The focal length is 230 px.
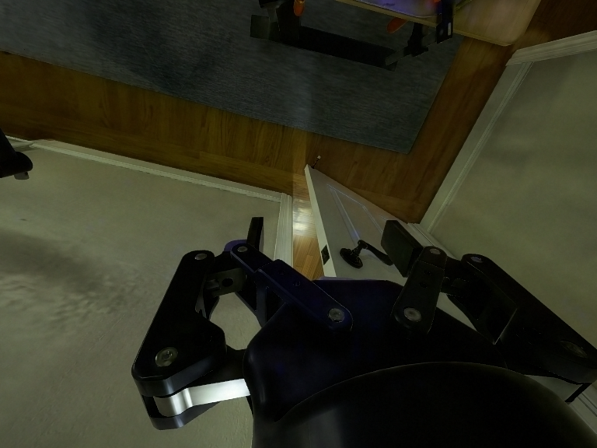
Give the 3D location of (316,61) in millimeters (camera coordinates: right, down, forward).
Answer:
(90, -800, 1111)

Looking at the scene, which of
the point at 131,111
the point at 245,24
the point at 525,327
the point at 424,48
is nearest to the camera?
the point at 525,327

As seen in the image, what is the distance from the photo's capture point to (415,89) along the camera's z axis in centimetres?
117.7

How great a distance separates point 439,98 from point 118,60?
1.63 meters

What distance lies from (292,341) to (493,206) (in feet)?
4.46

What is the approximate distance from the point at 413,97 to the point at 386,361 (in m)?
1.45

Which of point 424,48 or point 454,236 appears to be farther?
point 454,236

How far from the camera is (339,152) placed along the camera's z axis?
51.97 inches

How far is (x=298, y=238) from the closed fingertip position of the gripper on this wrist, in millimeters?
1418

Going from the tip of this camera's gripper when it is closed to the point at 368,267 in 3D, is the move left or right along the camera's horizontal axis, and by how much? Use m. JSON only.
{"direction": "right", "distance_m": 0.160}

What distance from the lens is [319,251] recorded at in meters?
1.64

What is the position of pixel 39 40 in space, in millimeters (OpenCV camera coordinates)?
(-1203, -853, 1050)

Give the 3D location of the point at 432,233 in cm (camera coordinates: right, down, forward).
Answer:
(84.0, 6.1, 141.8)

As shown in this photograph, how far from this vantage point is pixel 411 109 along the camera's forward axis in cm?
121.9

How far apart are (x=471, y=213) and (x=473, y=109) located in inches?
22.65

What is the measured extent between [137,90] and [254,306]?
1.50 metres

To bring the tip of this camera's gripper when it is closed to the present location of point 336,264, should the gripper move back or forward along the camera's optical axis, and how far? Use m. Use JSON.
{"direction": "forward", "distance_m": 0.316}

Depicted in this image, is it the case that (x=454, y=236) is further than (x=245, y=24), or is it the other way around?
(x=454, y=236)

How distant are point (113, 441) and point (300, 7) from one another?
876mm

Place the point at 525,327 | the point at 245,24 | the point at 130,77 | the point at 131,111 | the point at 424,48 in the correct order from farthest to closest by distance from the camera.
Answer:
the point at 131,111
the point at 130,77
the point at 245,24
the point at 424,48
the point at 525,327

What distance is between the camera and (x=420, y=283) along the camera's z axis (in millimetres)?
89

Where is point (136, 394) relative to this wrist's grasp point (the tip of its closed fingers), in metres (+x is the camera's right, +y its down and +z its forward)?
(-0.301, 0.299, 0.224)

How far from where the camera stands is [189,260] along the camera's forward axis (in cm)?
10.1

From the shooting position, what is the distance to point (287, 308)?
3.27 inches

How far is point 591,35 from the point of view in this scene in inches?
32.55

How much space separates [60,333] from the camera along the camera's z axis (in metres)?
0.45

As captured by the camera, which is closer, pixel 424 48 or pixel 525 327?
pixel 525 327
